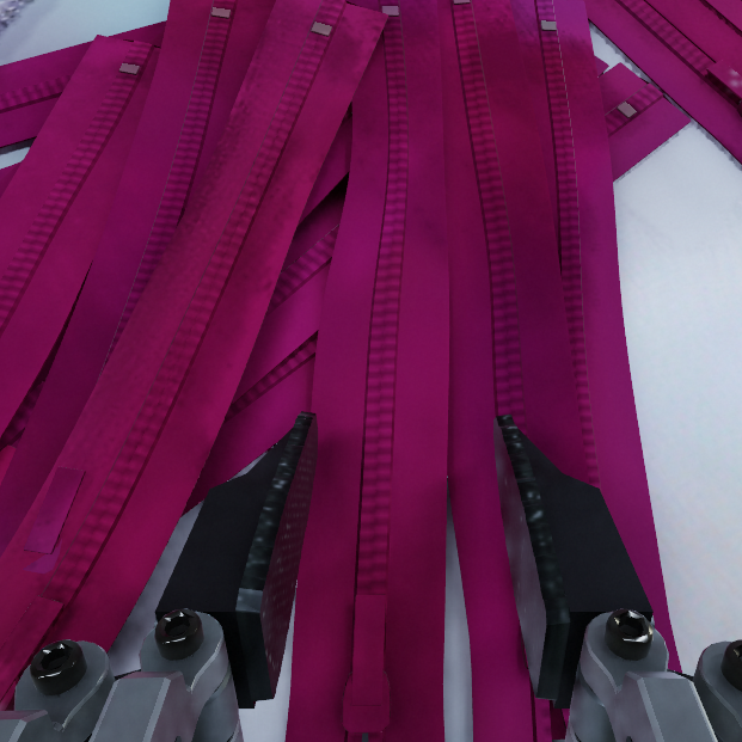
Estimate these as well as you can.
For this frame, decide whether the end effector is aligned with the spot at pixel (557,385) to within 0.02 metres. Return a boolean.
False
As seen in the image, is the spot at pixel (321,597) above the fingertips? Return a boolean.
False.
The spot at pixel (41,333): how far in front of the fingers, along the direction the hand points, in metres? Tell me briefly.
The spot at pixel (41,333): 0.012 metres.
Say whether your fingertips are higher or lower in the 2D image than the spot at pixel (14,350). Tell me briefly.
The fingertips are lower in the 2D image.
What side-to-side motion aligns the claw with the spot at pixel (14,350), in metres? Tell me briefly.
My estimate is 0.089 metres left.
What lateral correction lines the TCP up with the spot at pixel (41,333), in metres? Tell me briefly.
Roughly 0.084 metres left for the spot at pixel (41,333).
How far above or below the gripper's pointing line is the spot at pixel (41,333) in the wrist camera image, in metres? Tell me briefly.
Move 0.018 metres up.
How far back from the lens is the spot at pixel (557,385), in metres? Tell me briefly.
The camera is 0.152 metres from the spot at pixel (557,385).
